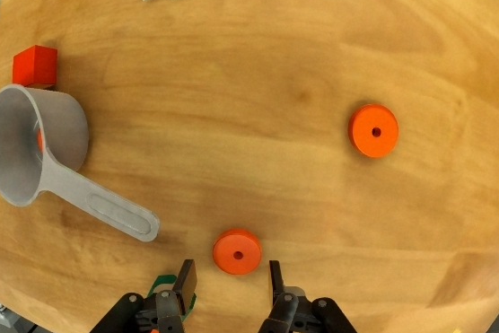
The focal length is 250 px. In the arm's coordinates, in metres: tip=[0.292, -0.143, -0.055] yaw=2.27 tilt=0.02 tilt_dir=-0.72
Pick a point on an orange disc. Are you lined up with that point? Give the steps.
Orange disc: pixel (251, 253)
Spot straight below the gripper: (233, 261)
Gap right in the picture ≈ 0.014 m
Gap up in the picture ≈ 0.008 m
Picture right, in the arm's axes = (cos(yaw), sin(yaw)) = (cos(2.27), sin(2.27)) = (-0.644, 0.765)
Picture up, in the arm's axes = (-sin(yaw), cos(yaw)) = (-0.765, -0.644)
Move = gap right * picture right + gap up * picture up = 0.014 * (-0.644, 0.765) + 0.008 * (-0.765, -0.644) = (-0.015, 0.006) m
Target = tip + move = (0.292, -0.143) + (-0.015, 0.006) = (0.277, -0.137) m
Distance to move = sqrt((-0.015)^2 + 0.006^2) = 0.016 m
Lined up (within 0.02 m)? 0.016 < 0.02, so yes
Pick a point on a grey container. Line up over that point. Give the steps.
Grey container: pixel (39, 173)
Spot straight below the gripper: (233, 261)
Gap right in the picture ≈ -0.172 m
Gap up in the picture ≈ 0.075 m
Picture right, in the arm's axes = (cos(yaw), sin(yaw)) = (cos(2.27), sin(2.27)) = (-0.644, 0.765)
Picture up, in the arm's axes = (-sin(yaw), cos(yaw)) = (-0.765, -0.644)
Move = gap right * picture right + gap up * picture up = -0.172 * (-0.644, 0.765) + 0.075 * (-0.765, -0.644) = (0.053, -0.180) m
Target = tip + move = (0.292, -0.143) + (0.053, -0.180) = (0.345, -0.323) m
Distance to move = sqrt(0.053^2 + (-0.180)^2) = 0.188 m
Already lined up (within 0.02 m)? 0.188 >= 0.02, so no
